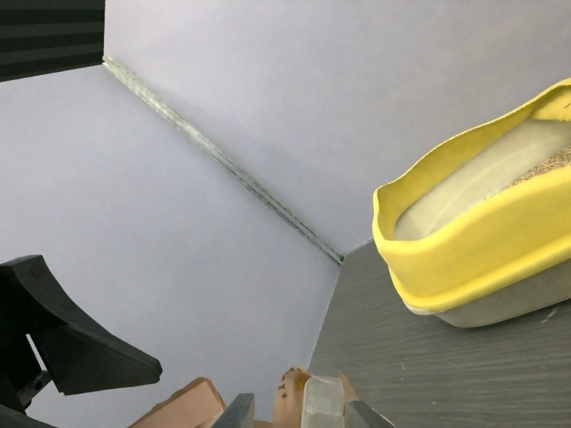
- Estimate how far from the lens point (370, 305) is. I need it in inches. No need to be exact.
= 21
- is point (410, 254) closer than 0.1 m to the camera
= no
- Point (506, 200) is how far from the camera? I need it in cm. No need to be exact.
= 23
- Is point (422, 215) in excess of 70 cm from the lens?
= no
